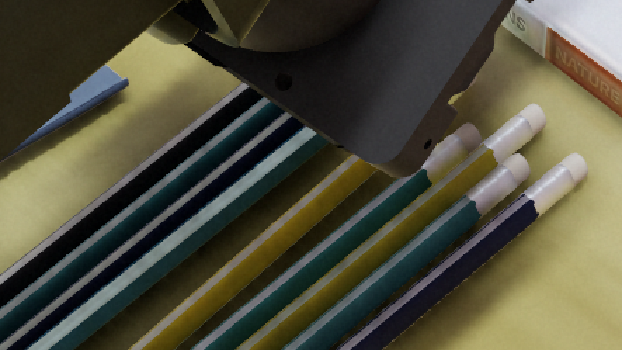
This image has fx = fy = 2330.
Q1. From the camera, how far is the dark blue striped pencil near column 549, row 186 in inches?
A1. 21.9

Q2. Camera distance of the point at column 222, row 305 in inches?
A2. 21.3

Q3. Compute the depth of the point at column 45, row 85 in camera coordinates. Give it in inches.
A3. 15.9

Q4. what depth is the point at column 431, row 194 at
Give it in inches.
A4. 21.8

Q5. Can you measure the teal striped pencil near column 195, row 236 to the point at column 207, row 173 in inches?
A5. 0.9

Q6. Depth to the yellow pencil near column 267, row 249, please. Give it in inches.
A6. 21.5

Q7. closer one? the point at column 534, row 41 / the point at column 485, row 6
A7. point at column 485, row 6

